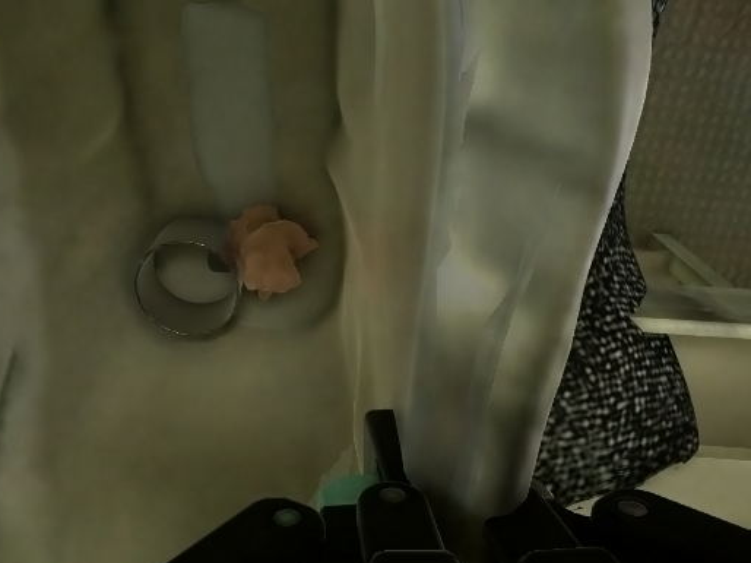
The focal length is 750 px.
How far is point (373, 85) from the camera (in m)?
0.273
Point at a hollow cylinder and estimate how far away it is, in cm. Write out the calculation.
Position in the image: (149, 293)
Endpoints: (174, 220), (199, 336)
Size in pixels = sqrt((199 - 174)^2 + (336 - 220)^2) = 119 px
Real size: about 6.3 cm
Depth = focal length * real size / size in pixels = 750 * 6.3 / 119 = 39.7 cm
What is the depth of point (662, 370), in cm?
59.3
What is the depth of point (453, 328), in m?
0.114
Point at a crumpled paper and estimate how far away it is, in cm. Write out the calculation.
Position in the image: (284, 242)
Endpoints: (236, 220), (300, 283)
Size in pixels = sqrt((300 - 236)^2 + (283 - 220)^2) = 90 px
Real size: about 4.7 cm
Depth = focal length * real size / size in pixels = 750 * 4.7 / 90 = 39.2 cm
